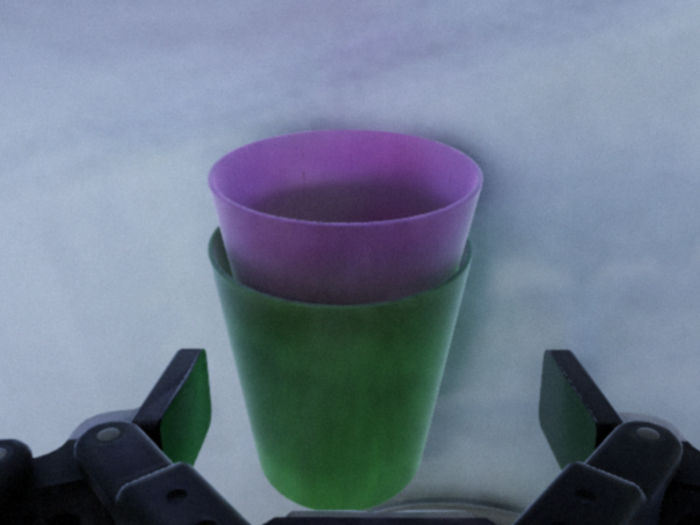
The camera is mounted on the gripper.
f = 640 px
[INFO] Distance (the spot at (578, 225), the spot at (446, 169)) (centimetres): 4.6
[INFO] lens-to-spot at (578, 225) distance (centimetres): 20.0
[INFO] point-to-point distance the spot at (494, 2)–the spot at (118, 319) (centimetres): 20.5
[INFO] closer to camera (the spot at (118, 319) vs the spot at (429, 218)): spot at (429, 218)
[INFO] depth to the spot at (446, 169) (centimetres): 19.8
